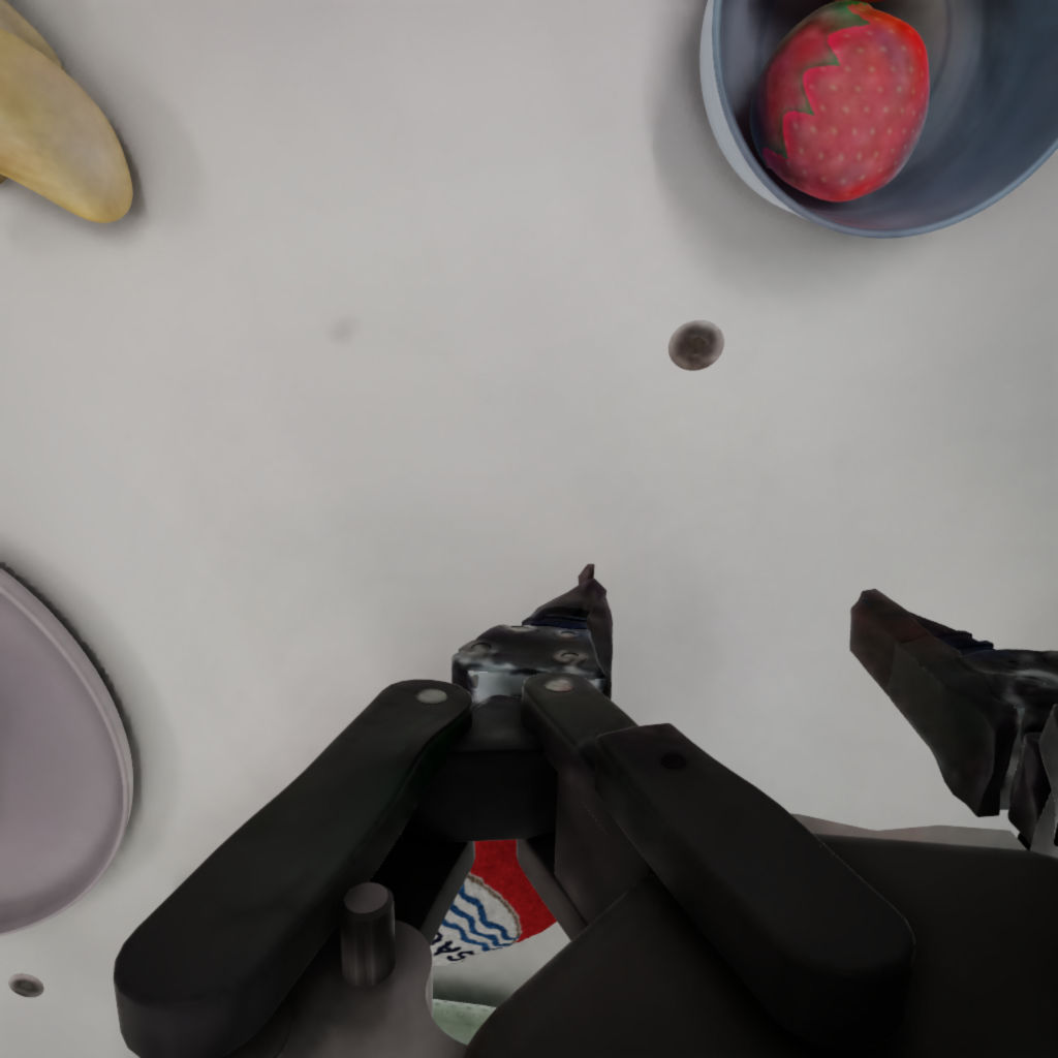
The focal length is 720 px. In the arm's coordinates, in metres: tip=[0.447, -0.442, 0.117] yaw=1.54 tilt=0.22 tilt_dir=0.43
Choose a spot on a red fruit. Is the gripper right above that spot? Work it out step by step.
Red fruit: at (836, 96)
Where the gripper would land: (653, 457)
Gap right in the image ~ 0.037 m
Gap up in the image ~ 0.124 m
Image right, in the arm's axes = (cos(yaw), sin(yaw)) = (cos(1.54), sin(1.54)) = (0.031, 1.000)
Image up, in the arm's axes = (-sin(yaw), cos(yaw)) = (-1.000, 0.031)
Move = gap right * image right + gap up * image up = 0.037 * (0.031, 1.000) + 0.124 * (-1.000, 0.031) = (-0.123, 0.041) m
Goal = tip + move = (0.447, -0.442) + (-0.123, 0.041) = (0.324, -0.401) m
Distance to move = sqrt((-0.123)**2 + 0.041**2) = 0.130 m
Lined up (within 0.02 m)? 0.130 >= 0.02, so no
